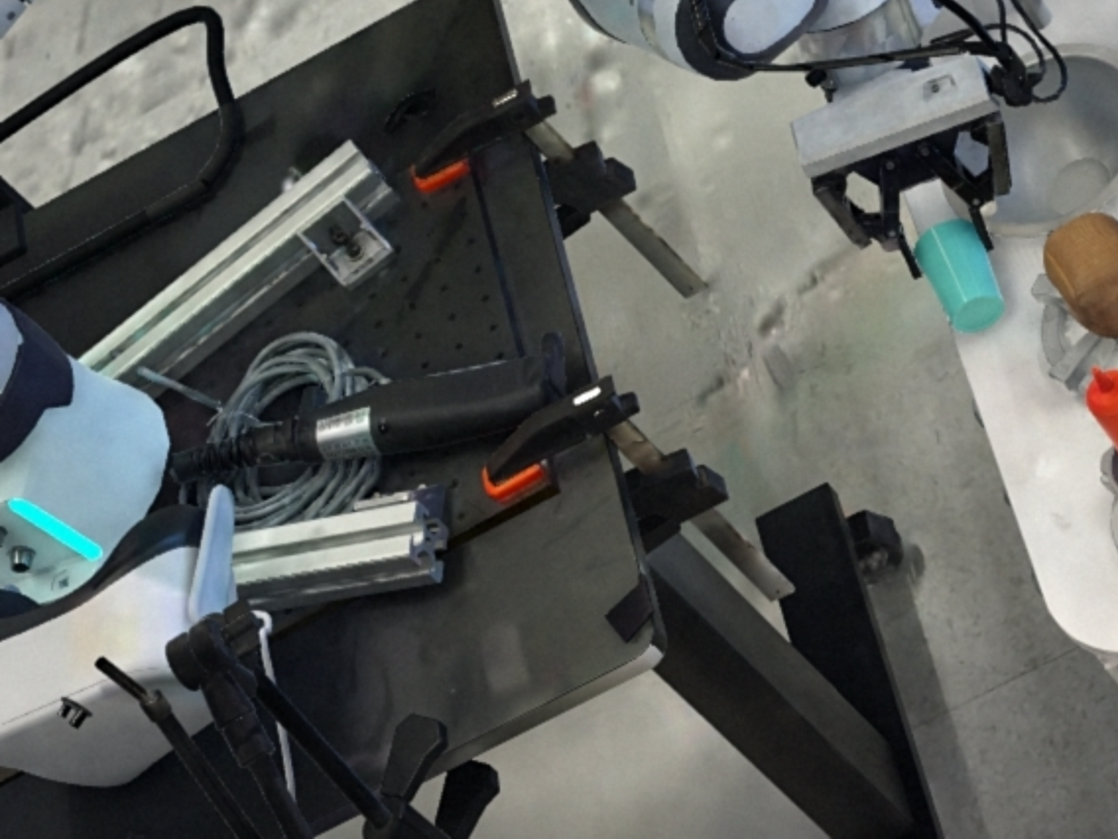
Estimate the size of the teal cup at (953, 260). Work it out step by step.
Real size ~ 7.9 cm
Opposite edges: (937, 224), (985, 328)
Size in the image = sqrt((985 - 937)**2 + (328 - 224)**2) = 115 px
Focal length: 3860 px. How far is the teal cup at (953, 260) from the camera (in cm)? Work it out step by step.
Depth = focal length * real size / size in the image = 3860 * 7.9 / 115 = 265.2 cm
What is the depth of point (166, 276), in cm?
261.6
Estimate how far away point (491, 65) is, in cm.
258.2
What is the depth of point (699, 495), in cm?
239.5
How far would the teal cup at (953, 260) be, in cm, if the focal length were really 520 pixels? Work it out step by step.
Depth = focal length * real size / size in the image = 520 * 7.9 / 115 = 35.7 cm
